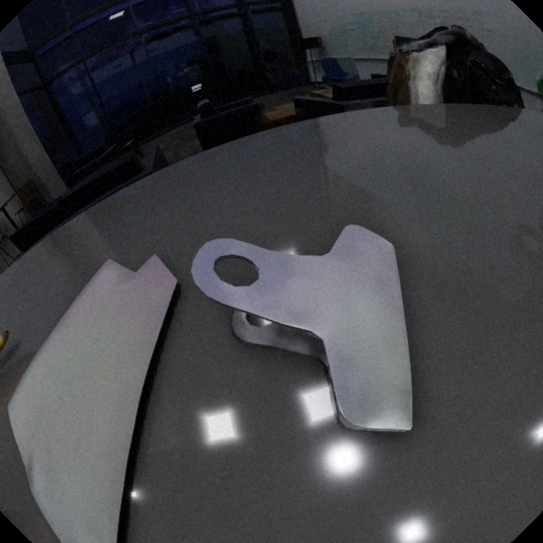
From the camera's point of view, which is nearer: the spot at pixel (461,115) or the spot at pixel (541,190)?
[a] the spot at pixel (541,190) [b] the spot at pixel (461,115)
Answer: a
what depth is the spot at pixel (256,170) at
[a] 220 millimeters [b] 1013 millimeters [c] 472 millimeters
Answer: a
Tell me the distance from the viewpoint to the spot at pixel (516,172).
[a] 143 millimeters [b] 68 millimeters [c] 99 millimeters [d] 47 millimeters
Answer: a
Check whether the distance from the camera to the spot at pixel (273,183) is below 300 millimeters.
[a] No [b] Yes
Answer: b
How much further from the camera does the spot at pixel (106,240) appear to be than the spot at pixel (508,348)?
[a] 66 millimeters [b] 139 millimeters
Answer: b
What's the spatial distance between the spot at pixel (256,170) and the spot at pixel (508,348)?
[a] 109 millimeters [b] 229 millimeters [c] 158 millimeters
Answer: b
